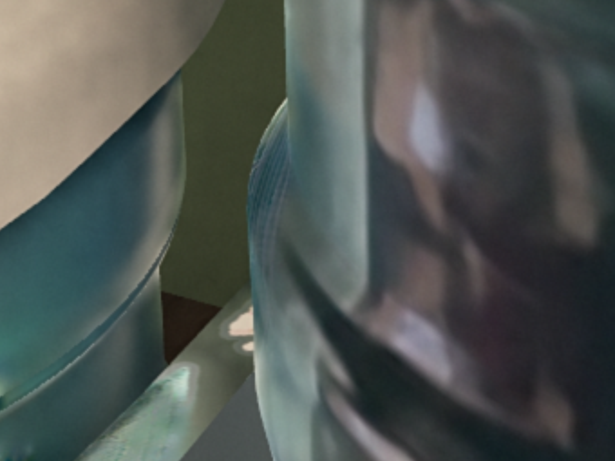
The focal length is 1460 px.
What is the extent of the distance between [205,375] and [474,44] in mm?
172

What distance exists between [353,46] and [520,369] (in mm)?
49

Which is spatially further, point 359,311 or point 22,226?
point 22,226

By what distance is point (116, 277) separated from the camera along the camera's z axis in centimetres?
30.3

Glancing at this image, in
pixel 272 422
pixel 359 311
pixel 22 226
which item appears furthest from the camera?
pixel 22 226

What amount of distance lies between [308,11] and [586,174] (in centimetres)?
6.4

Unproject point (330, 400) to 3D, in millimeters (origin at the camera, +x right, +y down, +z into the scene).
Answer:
(3, 25, 213)

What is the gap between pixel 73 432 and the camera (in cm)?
31.5

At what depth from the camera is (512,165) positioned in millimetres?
172

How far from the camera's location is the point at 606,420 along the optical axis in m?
0.175

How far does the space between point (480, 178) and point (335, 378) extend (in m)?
0.045

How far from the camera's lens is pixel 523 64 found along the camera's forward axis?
0.165 metres

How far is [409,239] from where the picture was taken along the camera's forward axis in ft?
0.641

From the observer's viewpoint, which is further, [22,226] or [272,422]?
[22,226]

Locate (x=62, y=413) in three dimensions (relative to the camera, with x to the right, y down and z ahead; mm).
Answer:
(-52, 39, 309)

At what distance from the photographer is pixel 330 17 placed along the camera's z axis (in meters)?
0.203

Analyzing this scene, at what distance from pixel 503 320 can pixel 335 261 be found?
0.042 metres

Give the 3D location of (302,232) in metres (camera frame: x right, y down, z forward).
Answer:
(-0.001, 0.000, 0.231)

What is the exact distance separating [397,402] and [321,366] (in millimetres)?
18

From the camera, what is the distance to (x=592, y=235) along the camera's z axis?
16.6 centimetres

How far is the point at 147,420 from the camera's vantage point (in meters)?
0.312

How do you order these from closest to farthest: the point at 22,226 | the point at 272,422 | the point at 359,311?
the point at 359,311, the point at 272,422, the point at 22,226
